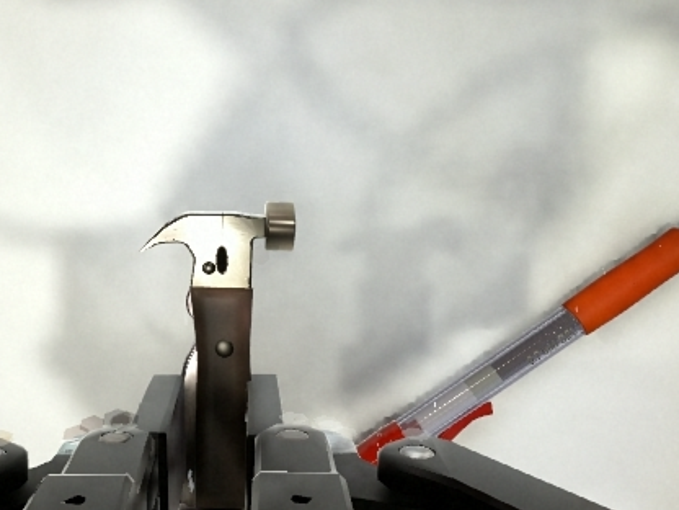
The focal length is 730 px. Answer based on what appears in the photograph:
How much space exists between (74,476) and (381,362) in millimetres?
143

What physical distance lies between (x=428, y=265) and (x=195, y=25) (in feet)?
0.322

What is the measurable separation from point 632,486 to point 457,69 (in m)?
0.137

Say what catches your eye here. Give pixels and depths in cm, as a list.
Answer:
- hammer keychain (208,486): 15.4 cm
- pen (643,283): 21.9 cm

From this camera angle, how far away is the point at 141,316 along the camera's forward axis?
0.706 ft

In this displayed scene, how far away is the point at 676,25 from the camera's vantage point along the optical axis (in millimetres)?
224

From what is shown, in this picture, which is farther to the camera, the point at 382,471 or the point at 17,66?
the point at 17,66

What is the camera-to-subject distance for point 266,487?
8.9 cm

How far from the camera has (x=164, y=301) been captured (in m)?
0.215

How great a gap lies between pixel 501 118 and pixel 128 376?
5.30 inches

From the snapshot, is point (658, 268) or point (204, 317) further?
point (658, 268)

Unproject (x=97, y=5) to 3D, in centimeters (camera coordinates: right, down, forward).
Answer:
(-7.0, -7.2, 20.3)

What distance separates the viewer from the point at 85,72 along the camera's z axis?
0.205 m

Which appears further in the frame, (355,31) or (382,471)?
(355,31)

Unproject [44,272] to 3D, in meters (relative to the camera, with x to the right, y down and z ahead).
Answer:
(-0.088, 0.005, 0.210)

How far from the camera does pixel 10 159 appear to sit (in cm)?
20.5

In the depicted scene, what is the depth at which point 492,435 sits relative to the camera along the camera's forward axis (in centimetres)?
23.2

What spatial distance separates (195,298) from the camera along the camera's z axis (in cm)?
15.0
